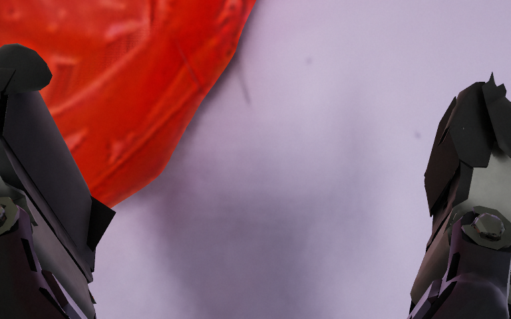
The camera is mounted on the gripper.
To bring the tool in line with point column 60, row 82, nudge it left.
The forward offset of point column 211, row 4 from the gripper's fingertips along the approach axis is 87 mm.
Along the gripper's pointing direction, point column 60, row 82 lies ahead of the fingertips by 58 mm.
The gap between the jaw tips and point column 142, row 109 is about 87 mm.
